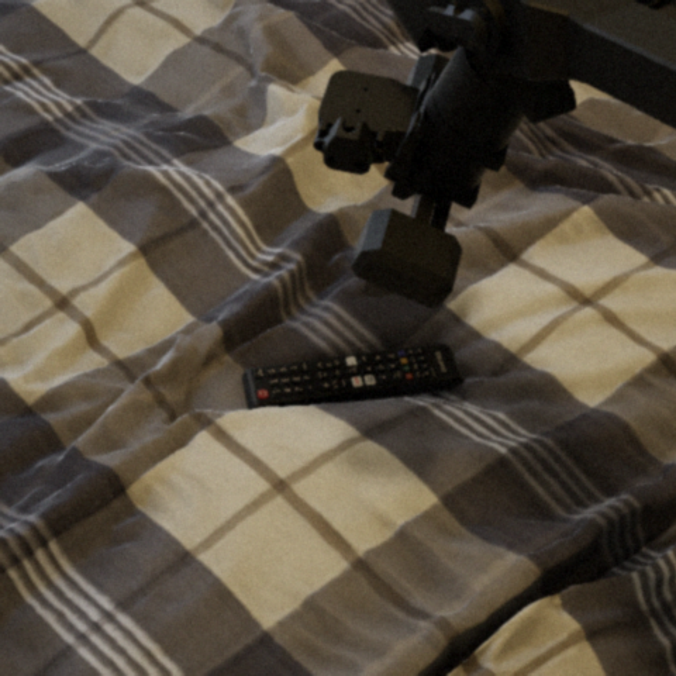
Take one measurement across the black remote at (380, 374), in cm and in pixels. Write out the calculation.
True size ≈ 16.9 cm
Endpoints: (243, 392), (459, 365)
Size in pixels = √((459 - 243)² + (392 - 365)²) = 218 px
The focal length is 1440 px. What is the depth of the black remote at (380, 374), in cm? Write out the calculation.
Distance from the camera = focal length × true size / size in pixels = 1440 × 16.9 / 218 = 111.6 cm
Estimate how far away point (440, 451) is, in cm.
104.4
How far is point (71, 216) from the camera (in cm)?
119.4
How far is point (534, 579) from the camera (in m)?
0.972
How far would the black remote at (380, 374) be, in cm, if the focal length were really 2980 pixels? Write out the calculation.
Distance from the camera = focal length × true size / size in pixels = 2980 × 16.9 / 218 = 231.0 cm
